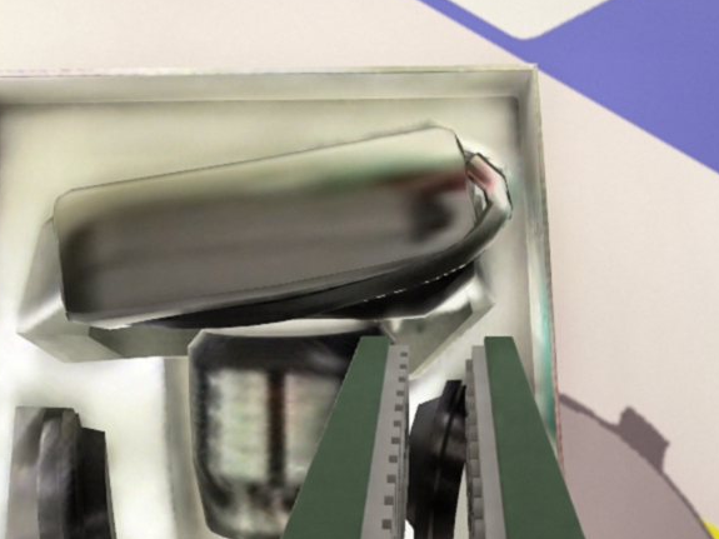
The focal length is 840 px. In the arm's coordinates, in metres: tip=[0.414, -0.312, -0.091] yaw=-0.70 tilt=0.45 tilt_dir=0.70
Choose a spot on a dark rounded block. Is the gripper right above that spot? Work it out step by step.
Dark rounded block: pixel (146, 254)
Spot straight below the gripper: (435, 409)
Error right in the picture ~ -0.049 m
Error up in the picture ~ 0.025 m
Picture right, in the arm's axes = (cos(yaw), sin(yaw)) = (cos(-0.70), sin(-0.70)) = (0.765, -0.644)
Picture up, in the arm's axes = (-sin(yaw), cos(yaw)) = (0.644, 0.765)
Move = error right * picture right + error up * picture up = -0.049 * (0.765, -0.644) + 0.025 * (0.644, 0.765) = (-0.021, 0.051) m
Target = tip + move = (0.414, -0.312) + (-0.021, 0.051) = (0.393, -0.261) m
Distance to move = sqrt((-0.021)**2 + 0.051**2) = 0.055 m
Lined up (within 0.02 m)? 0.055 >= 0.02, so no
